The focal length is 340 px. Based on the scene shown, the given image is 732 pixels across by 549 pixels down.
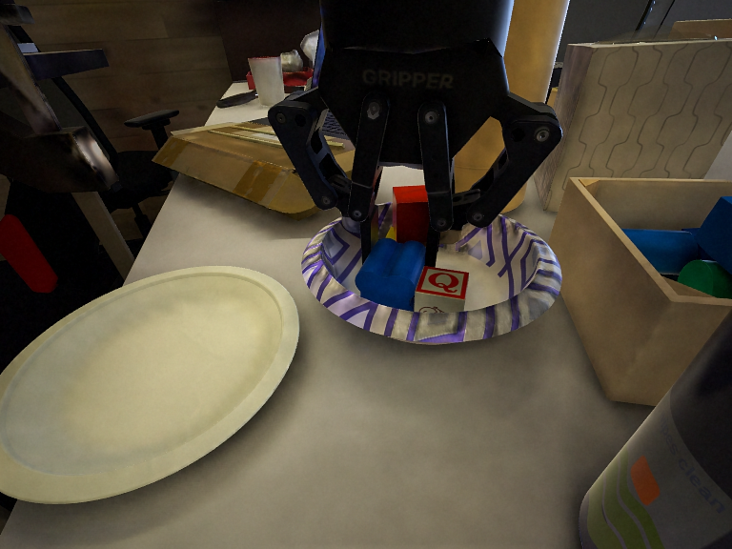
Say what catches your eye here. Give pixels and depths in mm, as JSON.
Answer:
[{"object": "white plate", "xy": [124, 431], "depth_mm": 155}]

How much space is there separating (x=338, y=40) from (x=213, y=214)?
0.275m

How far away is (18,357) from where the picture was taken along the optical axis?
0.177 m

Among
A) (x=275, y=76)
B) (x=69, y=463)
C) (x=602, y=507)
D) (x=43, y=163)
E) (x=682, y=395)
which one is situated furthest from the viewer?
(x=275, y=76)

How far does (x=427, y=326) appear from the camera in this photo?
15.0 centimetres

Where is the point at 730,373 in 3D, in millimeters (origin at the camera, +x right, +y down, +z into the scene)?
(70, 19, 64)

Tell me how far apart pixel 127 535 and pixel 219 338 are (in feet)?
0.316

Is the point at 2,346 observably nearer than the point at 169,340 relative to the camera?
No

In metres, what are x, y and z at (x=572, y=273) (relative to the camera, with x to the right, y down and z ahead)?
(0.128, -0.001, 0.207)

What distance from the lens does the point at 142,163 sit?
1438 mm

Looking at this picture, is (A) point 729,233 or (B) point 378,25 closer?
(B) point 378,25

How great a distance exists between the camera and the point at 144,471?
127 mm

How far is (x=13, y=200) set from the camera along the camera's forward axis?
0.808ft

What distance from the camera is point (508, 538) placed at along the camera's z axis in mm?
118

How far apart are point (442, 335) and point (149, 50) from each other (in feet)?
6.503

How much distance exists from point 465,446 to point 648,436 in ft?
0.239

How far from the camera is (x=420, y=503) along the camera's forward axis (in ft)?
0.420

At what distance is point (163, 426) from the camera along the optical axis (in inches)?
6.15
